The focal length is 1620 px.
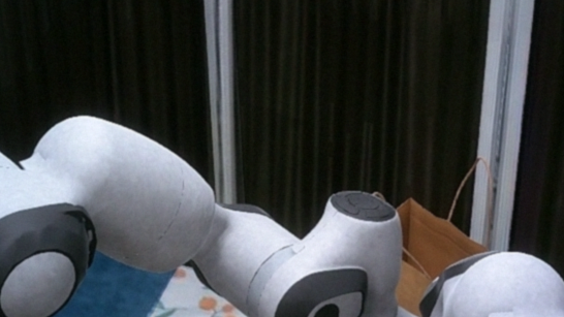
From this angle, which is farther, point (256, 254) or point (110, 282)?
point (110, 282)

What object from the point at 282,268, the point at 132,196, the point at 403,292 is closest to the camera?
the point at 132,196

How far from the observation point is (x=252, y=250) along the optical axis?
164.7cm

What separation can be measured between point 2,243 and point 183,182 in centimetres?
20.8

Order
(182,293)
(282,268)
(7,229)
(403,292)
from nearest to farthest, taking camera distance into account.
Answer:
(7,229) → (282,268) → (403,292) → (182,293)

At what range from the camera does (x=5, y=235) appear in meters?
1.287

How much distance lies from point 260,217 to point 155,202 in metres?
0.300

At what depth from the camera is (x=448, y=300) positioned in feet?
4.184

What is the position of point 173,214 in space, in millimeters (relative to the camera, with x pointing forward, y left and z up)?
(1425, 95, -49)

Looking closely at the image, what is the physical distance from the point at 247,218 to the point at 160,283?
2.357ft

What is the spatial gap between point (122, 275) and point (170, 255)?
0.955 m

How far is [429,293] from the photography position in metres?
1.573

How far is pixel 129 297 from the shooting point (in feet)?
7.703

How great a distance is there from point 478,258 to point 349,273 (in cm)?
25.0

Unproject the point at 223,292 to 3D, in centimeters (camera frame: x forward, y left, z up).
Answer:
(167.6, 6.0, -13.8)

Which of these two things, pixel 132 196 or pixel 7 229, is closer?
pixel 7 229

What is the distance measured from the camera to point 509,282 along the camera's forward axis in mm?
1228

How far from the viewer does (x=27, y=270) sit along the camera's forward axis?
128.7 cm

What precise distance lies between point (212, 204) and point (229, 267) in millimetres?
194

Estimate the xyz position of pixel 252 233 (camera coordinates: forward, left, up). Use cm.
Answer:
(166.3, 3.0, -7.7)

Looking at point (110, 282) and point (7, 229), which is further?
point (110, 282)

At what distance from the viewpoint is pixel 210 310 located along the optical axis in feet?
7.608

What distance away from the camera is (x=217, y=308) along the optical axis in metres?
2.323
